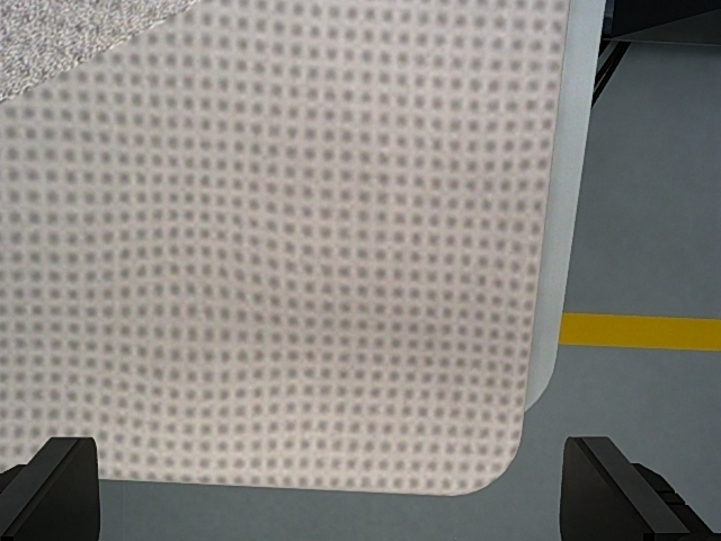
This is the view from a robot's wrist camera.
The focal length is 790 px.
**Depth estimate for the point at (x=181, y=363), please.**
The distance from the camera to the point at (x=181, y=363) is 370 mm.

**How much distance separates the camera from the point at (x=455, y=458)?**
The z-distance from the camera to the point at (x=455, y=458) is 382 mm.

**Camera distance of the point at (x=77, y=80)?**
The depth at the point at (x=77, y=80) is 344 mm.

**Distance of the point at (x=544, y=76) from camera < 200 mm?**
nope

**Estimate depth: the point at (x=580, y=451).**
The range from the camera to the point at (x=580, y=451) is 136 mm.

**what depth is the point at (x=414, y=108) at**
The point at (x=414, y=108) sits 348 mm from the camera.

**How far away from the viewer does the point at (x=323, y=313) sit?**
From where the picture was taken, the point at (x=323, y=313) is about 366 mm away.

